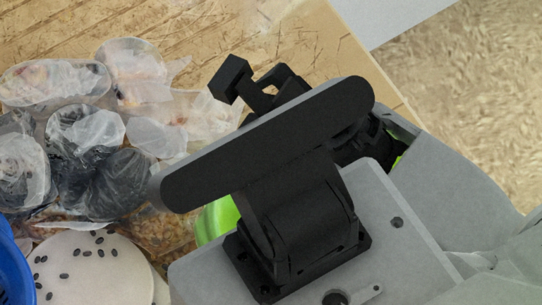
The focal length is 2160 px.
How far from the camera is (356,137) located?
207.2 centimetres

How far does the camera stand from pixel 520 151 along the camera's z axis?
11.005 ft

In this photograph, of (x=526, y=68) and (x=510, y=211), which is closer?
(x=510, y=211)

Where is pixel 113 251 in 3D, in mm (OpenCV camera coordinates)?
(-174, 110, 2385)

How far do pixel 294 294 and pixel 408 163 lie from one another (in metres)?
0.511

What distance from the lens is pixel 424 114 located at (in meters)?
3.388

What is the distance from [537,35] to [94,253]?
126.9 centimetres

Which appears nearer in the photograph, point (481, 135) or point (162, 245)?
point (162, 245)

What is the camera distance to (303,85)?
2245mm

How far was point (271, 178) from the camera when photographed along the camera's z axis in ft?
5.048

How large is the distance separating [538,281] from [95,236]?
843 mm

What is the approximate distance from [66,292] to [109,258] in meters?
0.062

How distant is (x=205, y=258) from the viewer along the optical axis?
1.601 metres

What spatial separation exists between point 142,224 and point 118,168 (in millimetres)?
68

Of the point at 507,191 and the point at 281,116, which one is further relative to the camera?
the point at 507,191

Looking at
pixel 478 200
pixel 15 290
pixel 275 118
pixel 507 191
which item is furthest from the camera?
pixel 507 191

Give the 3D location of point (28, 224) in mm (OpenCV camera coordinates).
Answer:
(-271, 80, 2411)

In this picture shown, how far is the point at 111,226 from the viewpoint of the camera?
240.1cm

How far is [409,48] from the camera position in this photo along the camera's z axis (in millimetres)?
3447

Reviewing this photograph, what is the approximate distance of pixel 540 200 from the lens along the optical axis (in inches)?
130.40

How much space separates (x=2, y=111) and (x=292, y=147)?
0.981 metres

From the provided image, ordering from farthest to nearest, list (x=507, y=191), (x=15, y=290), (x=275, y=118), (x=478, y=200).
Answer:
(x=507, y=191) > (x=15, y=290) > (x=478, y=200) > (x=275, y=118)

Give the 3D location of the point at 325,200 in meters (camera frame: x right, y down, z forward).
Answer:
(0.039, 0.034, 1.542)
